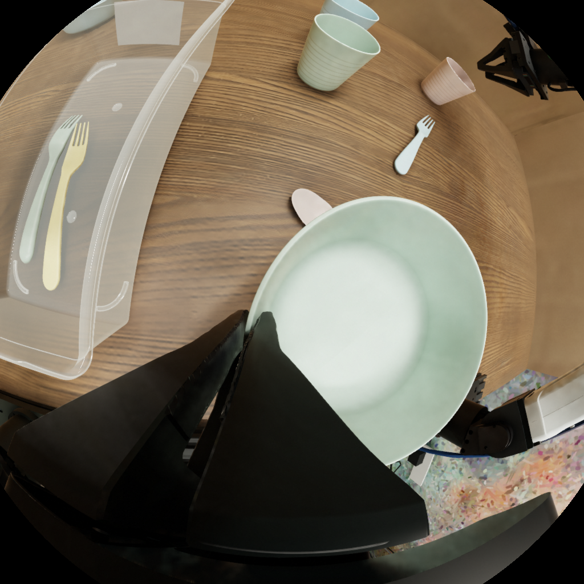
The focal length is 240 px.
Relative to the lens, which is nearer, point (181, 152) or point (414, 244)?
point (414, 244)

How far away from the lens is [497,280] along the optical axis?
0.348 m

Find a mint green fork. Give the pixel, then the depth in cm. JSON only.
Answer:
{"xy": [29, 248], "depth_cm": 12.0}

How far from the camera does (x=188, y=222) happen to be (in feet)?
0.596

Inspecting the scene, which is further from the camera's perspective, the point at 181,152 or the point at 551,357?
the point at 551,357

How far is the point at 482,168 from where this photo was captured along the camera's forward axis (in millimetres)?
337

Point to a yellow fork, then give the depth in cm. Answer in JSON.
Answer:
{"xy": [70, 160], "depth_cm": 13.1}

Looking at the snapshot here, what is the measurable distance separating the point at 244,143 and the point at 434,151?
0.288 m

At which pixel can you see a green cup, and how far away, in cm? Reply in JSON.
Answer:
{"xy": [321, 52], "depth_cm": 15.1}

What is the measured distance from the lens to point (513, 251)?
0.383 metres

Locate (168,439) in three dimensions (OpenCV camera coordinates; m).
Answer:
(-0.018, 0.021, 0.027)

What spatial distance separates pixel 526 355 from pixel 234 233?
825mm

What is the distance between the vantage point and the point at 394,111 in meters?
0.254

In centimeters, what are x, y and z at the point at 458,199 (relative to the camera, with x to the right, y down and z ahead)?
(26.2, -14.5, 29.7)

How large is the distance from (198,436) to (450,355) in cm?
20.1

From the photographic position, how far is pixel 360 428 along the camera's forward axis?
0.111 meters

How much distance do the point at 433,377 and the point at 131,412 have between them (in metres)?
0.141

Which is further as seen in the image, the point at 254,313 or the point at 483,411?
the point at 483,411

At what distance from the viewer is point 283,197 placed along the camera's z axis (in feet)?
0.681

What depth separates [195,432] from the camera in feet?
0.593

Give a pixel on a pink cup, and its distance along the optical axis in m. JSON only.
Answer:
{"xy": [445, 90], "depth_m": 0.243}
